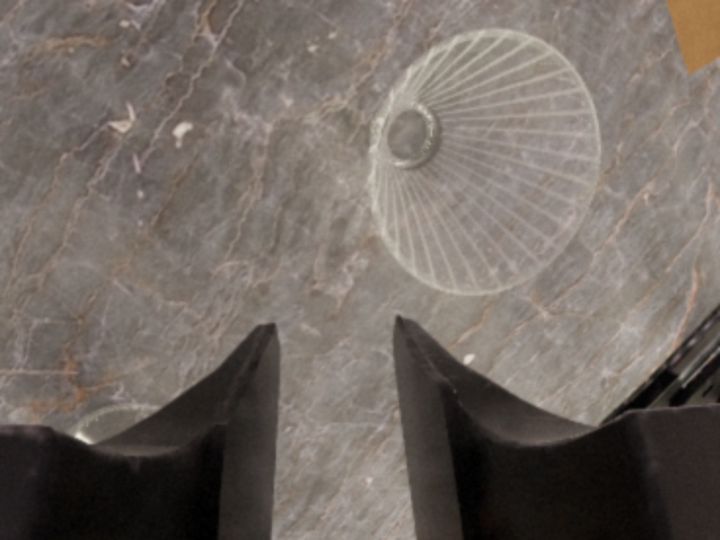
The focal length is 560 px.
Measured from the camera, the clear ribbed dripper near x=484, y=141 is 23.5cm away.
Relative to the camera, the spot at pixel x=658, y=357 is deeper than the spot at pixel x=55, y=159 by 19.3cm.
Between the spot at pixel x=163, y=249 and the clear ribbed dripper near x=484, y=141, the distance is 14.6cm.
Comparing the spot at pixel x=578, y=466 and the spot at pixel x=239, y=167, the more distant object is the spot at pixel x=239, y=167.
The spot at pixel x=662, y=110 lies at roughly 30.9cm from the camera.
